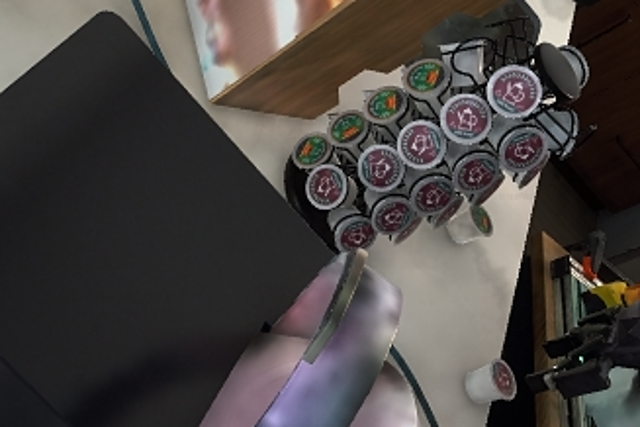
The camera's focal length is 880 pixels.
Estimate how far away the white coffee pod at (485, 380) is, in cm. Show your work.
Actual size ≈ 6.0 cm
Endpoints: (465, 383), (514, 377)
Apparent size = √((514 - 465)² + (383 - 377)²) = 49 px
Distance = focal length × actual size / apparent size = 880 × 6.0 / 49 = 107.8 cm
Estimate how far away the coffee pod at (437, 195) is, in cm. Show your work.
Actual size ≈ 4.9 cm
Endpoints: (411, 195), (455, 195)
Apparent size = 455 - 411 = 44 px
Distance = focal length × actual size / apparent size = 880 × 4.9 / 44 = 98.0 cm
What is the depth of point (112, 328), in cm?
41.1
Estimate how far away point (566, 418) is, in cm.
133.6
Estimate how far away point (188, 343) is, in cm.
43.6
